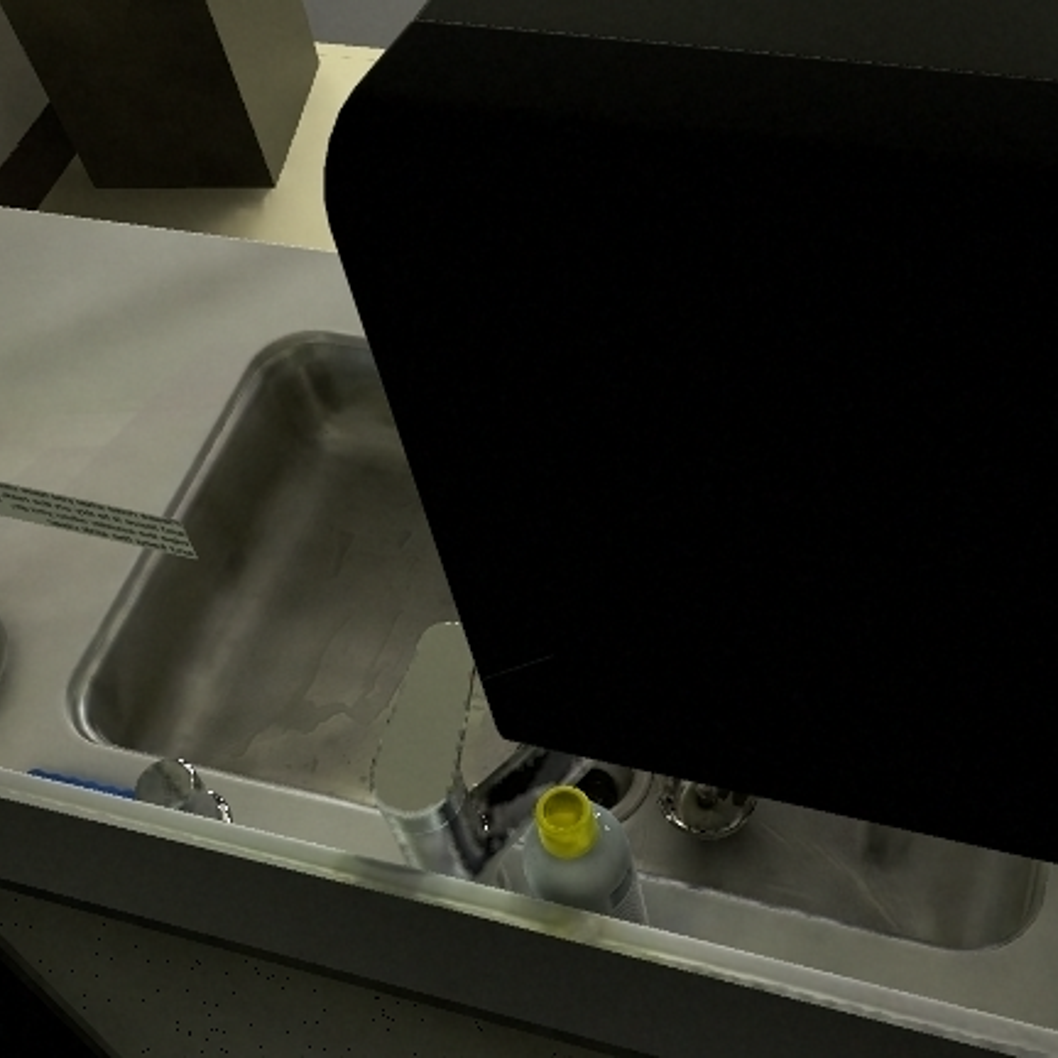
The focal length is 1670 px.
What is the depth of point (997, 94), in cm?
47.8
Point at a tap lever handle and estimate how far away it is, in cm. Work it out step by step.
Location: (405, 789)
Edges: (413, 832), (430, 627)
Size in pixels = sqrt((430 - 413)^2 + (832 - 627)^2) = 206 px
Physical size ≈ 12.5 cm
Distance = focal length * physical size / size in pixels = 1670 * 12.5 / 206 = 101.3 cm
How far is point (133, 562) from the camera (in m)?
1.343
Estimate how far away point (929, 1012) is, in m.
0.887
